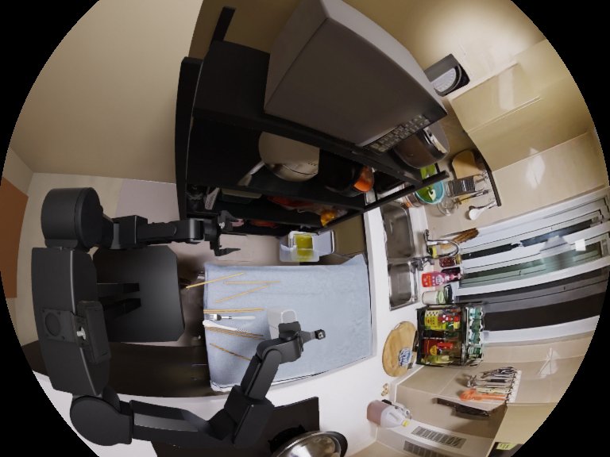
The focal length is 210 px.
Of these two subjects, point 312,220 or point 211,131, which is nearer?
point 211,131

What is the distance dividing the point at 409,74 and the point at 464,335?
1330 mm

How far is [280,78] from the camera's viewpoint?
359 millimetres

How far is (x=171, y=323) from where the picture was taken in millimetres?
1028

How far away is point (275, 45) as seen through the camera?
18.58 inches

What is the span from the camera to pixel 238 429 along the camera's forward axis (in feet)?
1.081

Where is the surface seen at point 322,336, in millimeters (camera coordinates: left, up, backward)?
(-53, -319, -572)

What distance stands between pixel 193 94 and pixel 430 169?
4.668ft

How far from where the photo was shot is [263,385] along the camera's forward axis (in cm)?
41.7

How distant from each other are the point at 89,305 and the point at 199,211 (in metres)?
0.965

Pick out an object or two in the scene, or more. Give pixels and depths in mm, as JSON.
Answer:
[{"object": "microwave oven", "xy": [357, 67], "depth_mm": 318}, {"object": "round chopping board", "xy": [408, 334], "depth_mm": 1094}]

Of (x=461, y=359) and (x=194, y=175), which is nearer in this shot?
(x=194, y=175)

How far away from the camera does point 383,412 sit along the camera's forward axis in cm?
76.1

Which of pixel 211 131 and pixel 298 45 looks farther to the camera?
pixel 211 131

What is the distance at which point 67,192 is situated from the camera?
0.205 m

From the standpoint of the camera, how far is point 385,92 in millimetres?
376

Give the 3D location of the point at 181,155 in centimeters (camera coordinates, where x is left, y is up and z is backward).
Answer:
(37.3, 22.0, -54.0)

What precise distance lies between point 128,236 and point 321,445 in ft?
3.300
